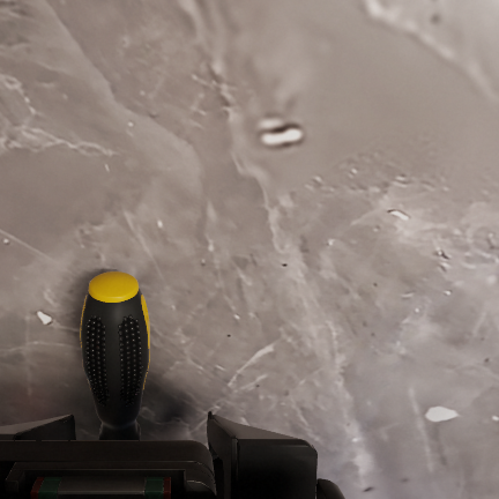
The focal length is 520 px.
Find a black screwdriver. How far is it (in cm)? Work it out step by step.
Pixel: (113, 385)
Endpoints: (82, 355), (149, 355)
Size in pixels = 149 − 82 = 67 px
Physical size ≈ 2.5 cm
Depth = focal length × physical size / size in pixels = 520 × 2.5 / 67 = 19.4 cm
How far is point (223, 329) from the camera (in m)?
0.21
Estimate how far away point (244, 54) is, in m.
0.17
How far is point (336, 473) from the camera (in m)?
0.25
